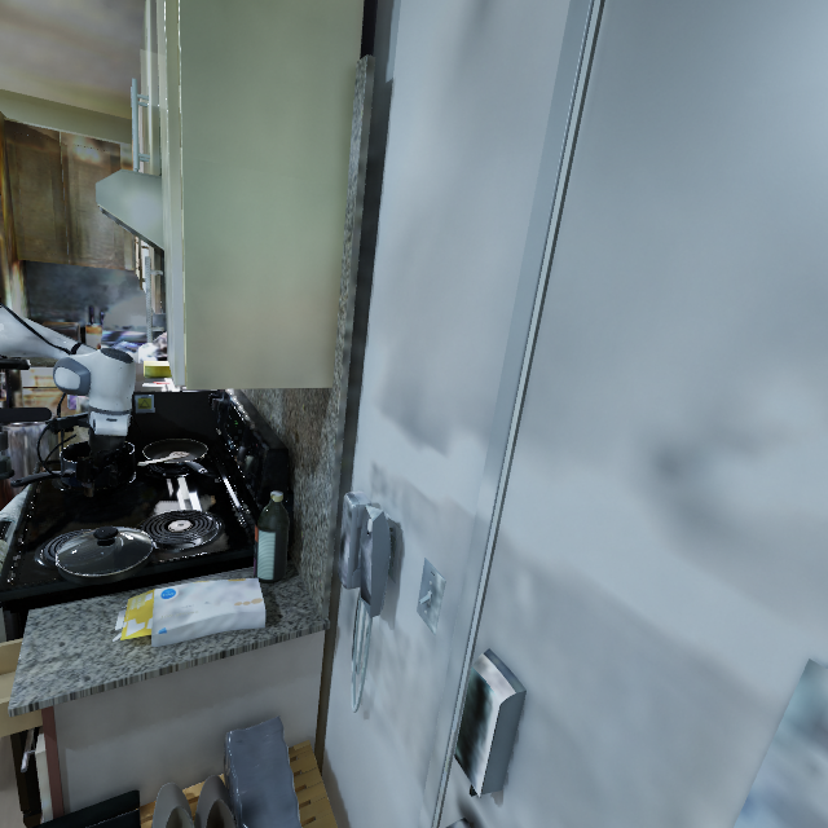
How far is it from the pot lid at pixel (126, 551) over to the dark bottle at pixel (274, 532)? A straight line from the pot lid at pixel (126, 551) to the dark bottle at pixel (274, 532) would be 1.2ft long.
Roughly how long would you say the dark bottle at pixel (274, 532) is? Along its longest axis, the dark bottle at pixel (274, 532) measures 0.7ft.
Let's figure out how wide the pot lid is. Width-wise, the pot lid comes in at 0.4ft.
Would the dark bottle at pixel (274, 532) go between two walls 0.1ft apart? no
